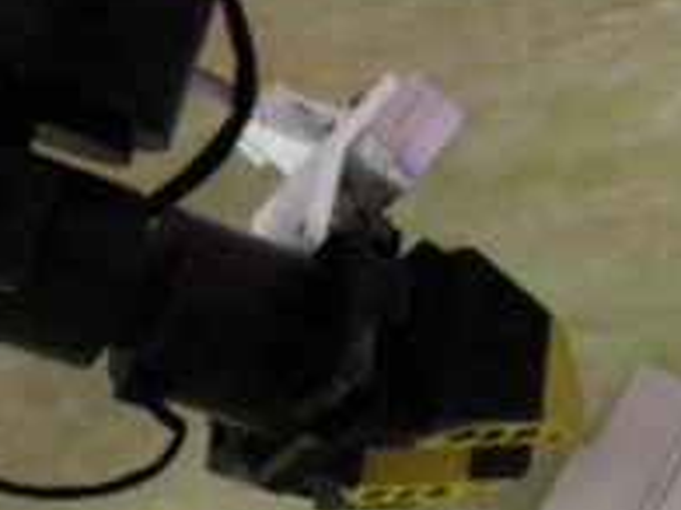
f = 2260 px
Which is nearest the camera out of pixel (445, 333) and pixel (497, 40)? pixel (445, 333)
Estimate the distance between the camera and pixel (291, 204). I need it in cm. 70.7
Please tell me the depth of pixel (518, 218) as seen from the camera. I need it in cm. 89.0
For my depth test, please say which of pixel (148, 165) and pixel (350, 172) is the farther object. pixel (148, 165)
distance camera pixel (36, 263)
I need it in cm. 63.8
